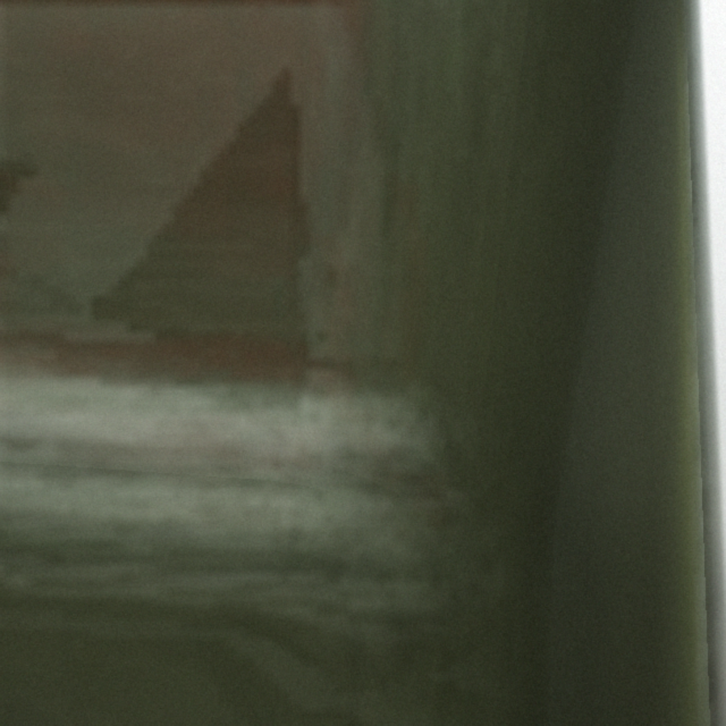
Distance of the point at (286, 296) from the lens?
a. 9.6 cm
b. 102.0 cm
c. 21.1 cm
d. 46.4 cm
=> d
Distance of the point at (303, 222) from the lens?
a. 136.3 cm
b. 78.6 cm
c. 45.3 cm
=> c
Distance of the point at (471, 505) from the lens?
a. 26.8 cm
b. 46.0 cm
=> b
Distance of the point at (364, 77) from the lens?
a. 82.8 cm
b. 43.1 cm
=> b
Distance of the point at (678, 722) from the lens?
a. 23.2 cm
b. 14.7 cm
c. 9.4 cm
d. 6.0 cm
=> a
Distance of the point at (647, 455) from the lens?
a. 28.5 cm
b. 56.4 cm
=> a
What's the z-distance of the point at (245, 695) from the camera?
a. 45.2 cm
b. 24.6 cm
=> a
